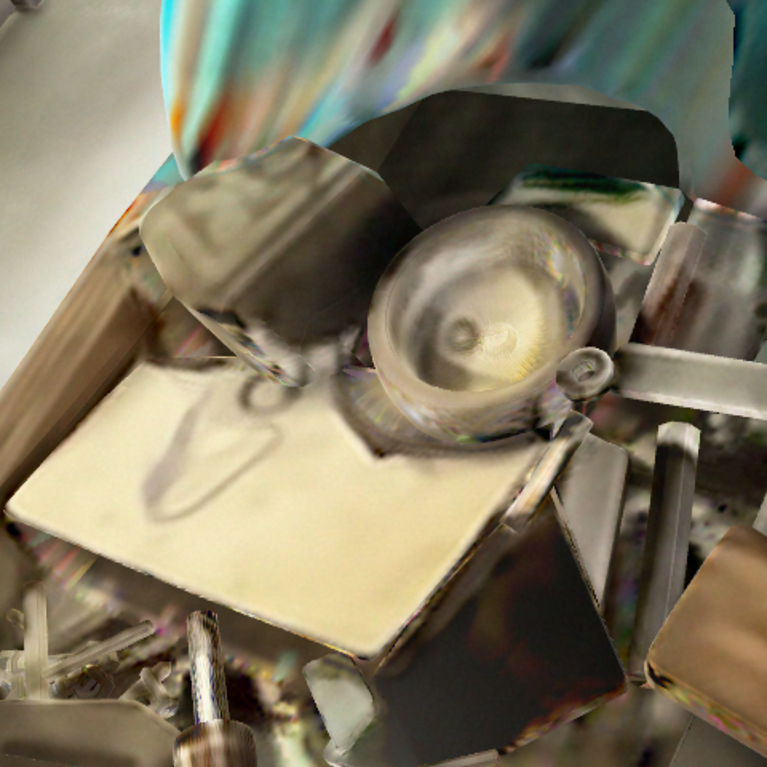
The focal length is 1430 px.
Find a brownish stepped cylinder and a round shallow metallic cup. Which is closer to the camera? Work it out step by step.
Brownish stepped cylinder: pixel (234, 739), depth ≈ 25.7 cm
Round shallow metallic cup: pixel (446, 352), depth ≈ 29.4 cm
Comparison: 25.7 < 29.4
Answer: brownish stepped cylinder
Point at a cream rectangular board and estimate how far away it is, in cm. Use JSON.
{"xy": [381, 494], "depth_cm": 27.8}
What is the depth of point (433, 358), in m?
0.293
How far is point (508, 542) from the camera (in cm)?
26.5
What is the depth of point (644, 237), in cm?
29.2
